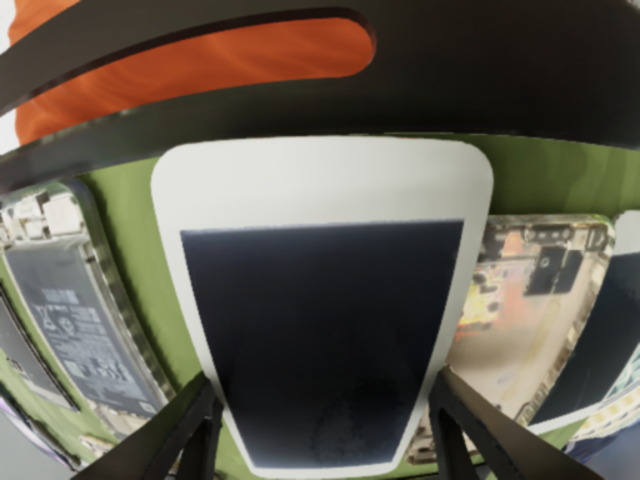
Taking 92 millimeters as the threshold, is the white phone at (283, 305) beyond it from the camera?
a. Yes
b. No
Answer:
b.
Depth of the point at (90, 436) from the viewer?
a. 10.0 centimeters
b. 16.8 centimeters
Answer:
b.
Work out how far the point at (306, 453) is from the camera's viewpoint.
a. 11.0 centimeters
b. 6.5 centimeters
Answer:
a.
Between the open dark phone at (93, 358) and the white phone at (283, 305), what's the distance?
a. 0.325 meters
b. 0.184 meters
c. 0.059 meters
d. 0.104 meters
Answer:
d.
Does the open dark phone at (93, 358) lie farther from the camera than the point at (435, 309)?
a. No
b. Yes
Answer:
b.
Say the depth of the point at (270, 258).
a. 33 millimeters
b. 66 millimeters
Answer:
b.
